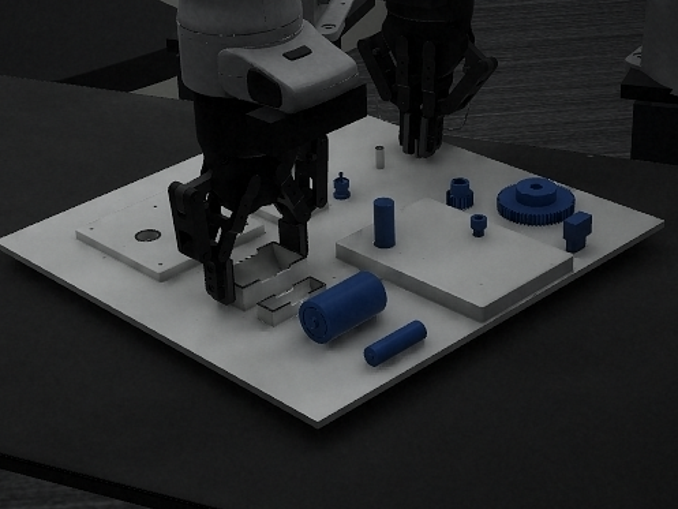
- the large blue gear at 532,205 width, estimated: 6.3cm
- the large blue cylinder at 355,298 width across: 3.3cm
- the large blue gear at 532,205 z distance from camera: 125.8cm
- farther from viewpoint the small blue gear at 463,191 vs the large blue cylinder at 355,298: The small blue gear
